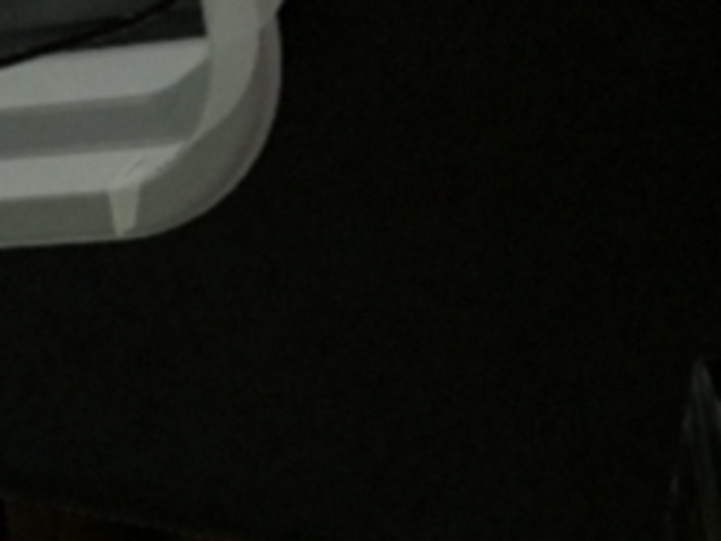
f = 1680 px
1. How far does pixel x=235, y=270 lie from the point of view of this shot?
0.538 m.
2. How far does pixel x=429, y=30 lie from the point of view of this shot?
0.494 m.
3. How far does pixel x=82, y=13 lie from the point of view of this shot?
0.495 m.
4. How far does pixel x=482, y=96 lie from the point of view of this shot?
0.497 m.
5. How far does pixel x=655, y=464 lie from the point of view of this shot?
0.524 m.
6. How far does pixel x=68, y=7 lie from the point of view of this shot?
0.495 m.
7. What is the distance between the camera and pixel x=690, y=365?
0.510 m.
